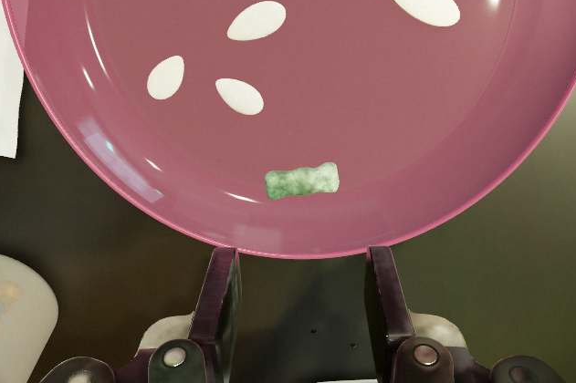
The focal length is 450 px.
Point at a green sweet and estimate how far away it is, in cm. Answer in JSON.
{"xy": [329, 177], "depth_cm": 18.1}
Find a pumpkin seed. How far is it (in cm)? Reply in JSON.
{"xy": [270, 15], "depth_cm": 15.6}
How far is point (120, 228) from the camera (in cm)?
20.5
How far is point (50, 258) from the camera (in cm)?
21.3
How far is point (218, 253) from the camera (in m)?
0.134
